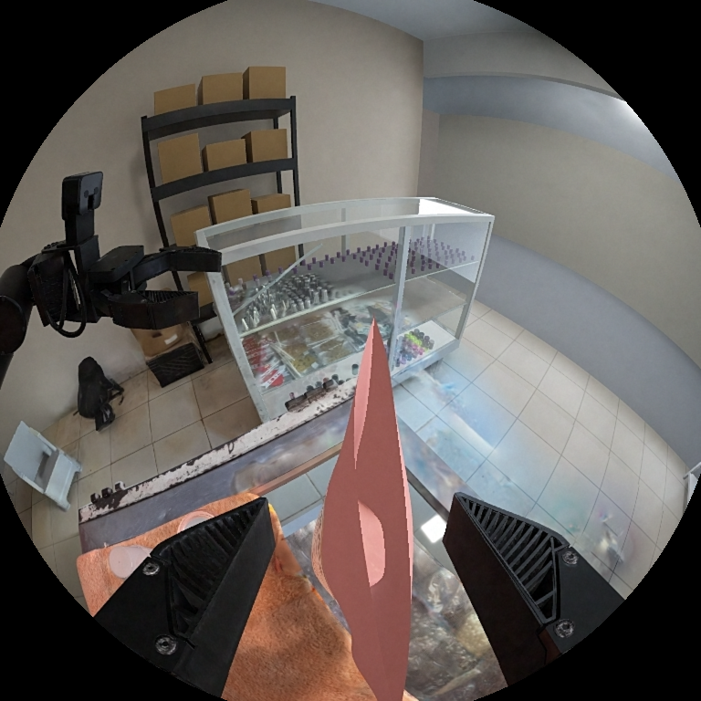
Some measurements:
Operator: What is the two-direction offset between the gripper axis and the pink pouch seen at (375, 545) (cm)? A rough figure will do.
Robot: 2 centimeters to the right; 10 centimeters down
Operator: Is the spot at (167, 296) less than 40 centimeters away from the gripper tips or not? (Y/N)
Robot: Y
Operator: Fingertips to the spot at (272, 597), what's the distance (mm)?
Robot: 165 millimeters
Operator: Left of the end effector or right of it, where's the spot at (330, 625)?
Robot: left
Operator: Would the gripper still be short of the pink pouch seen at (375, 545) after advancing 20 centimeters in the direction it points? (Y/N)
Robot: N
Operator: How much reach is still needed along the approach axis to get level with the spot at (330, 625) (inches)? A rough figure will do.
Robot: 1 inch
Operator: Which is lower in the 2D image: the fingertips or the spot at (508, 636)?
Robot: the spot at (508, 636)
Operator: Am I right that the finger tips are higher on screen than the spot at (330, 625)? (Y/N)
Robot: Y
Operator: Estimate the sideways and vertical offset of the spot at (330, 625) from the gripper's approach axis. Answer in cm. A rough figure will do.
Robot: 2 centimeters to the left; 16 centimeters down
